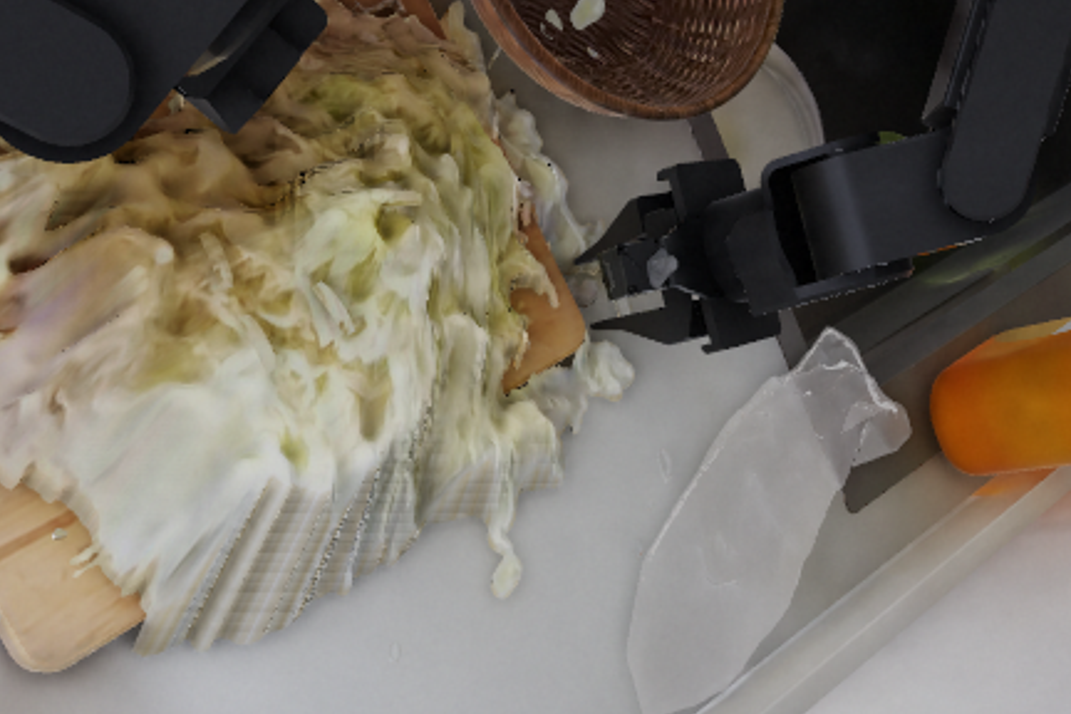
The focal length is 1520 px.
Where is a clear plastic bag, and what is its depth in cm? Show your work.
Location: (727, 539)
Opposite edges: (686, 486), (800, 567)
Span in pixels = √((800 - 686)² + (567 - 486)²) = 140 px
Physical span ≈ 8.9 cm
Distance = focal length × physical span / span in pixels = 1520 × 8.9 / 140 = 96.6 cm
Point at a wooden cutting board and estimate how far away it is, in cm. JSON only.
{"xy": [40, 591], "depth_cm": 67.1}
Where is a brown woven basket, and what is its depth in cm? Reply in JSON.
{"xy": [668, 58], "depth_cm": 93.7}
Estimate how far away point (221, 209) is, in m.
0.681
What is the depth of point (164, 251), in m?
0.657
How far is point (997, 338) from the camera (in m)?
1.084
